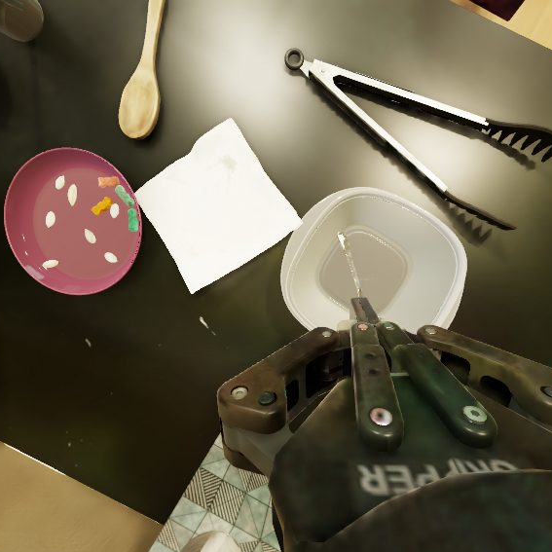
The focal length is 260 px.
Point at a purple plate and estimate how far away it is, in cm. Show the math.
Location: (23, 231)
Edges: (73, 147), (73, 294)
Size in the image = 294 - 147 = 147 px
Physical size ≈ 18.9 cm
Distance = focal length × physical size / size in the image = 260 × 18.9 / 147 = 33.4 cm
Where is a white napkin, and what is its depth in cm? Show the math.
Location: (226, 213)
Edges: (181, 158), (249, 260)
Size in the image = √((249 - 181)² + (260 - 158)²) = 123 px
Physical size ≈ 15.9 cm
Distance = focal length × physical size / size in the image = 260 × 15.9 / 123 = 33.6 cm
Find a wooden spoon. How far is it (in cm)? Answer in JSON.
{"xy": [146, 101], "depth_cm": 32.6}
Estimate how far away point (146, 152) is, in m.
0.34
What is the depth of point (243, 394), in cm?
8.2
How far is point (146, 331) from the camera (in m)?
0.36
